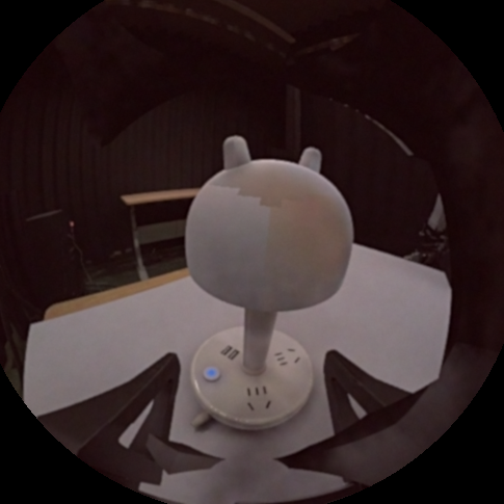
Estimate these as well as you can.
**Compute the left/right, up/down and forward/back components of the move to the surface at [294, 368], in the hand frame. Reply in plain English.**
To land the fingertips on the surface at [294, 368], translate the gripper 0.041m right, 0.068m down and 0.042m forward.

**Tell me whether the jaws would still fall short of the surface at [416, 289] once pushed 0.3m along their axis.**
No.

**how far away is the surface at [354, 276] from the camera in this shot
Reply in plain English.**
From the lens, the surface at [354, 276] is about 0.357m away.

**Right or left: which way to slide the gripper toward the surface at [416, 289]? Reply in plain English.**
From the hand's current position, the surface at [416, 289] is to the right.

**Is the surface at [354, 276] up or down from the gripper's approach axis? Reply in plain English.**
In the gripper's own frame, the vertical direction toward the surface at [354, 276] is down.

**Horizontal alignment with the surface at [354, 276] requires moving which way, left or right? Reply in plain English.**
From the hand's current position, the surface at [354, 276] is to the right.

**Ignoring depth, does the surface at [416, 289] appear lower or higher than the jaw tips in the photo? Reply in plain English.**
The surface at [416, 289] is higher in the photo.

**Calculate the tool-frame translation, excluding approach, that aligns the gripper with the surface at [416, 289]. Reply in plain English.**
The in-plane displacement from the gripper axis to the surface at [416, 289] amounts to 0.358m right and 0.095m down.

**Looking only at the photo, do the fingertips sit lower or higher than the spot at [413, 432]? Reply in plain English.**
In the photo, the fingertips appear higher than the spot at [413, 432].

